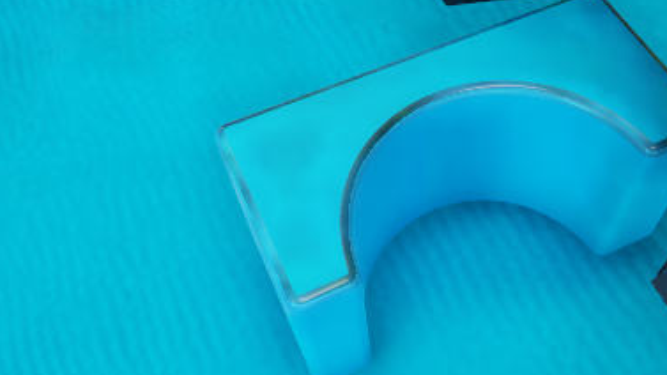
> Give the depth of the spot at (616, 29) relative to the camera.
about 101 mm
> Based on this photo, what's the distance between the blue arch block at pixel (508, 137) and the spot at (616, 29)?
about 22 mm
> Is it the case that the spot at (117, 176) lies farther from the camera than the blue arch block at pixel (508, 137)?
yep
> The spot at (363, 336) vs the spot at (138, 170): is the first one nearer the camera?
yep
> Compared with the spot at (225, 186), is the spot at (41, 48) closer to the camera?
nope
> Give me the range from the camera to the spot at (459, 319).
about 110 mm
